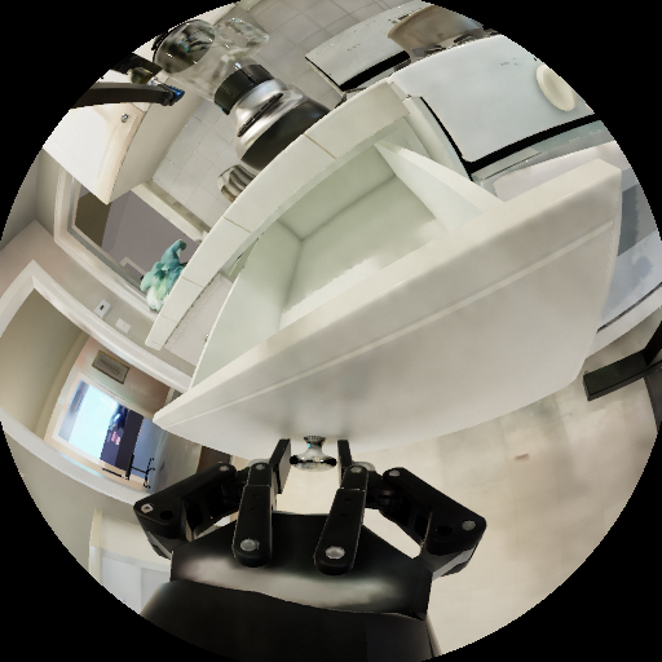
How far is the drawer at (371,330) from me, looking through this camera (m)?
Looks like 0.066 m.

How much distance separates the camera from the spot at (400,247) (m)?
Roughly 0.274 m.

What's the camera depth reading for the spot at (308,179) (m)?
Its depth is about 0.248 m.

At what distance from the camera does the spot at (352,295) appear (m)?
Maybe 0.068 m.

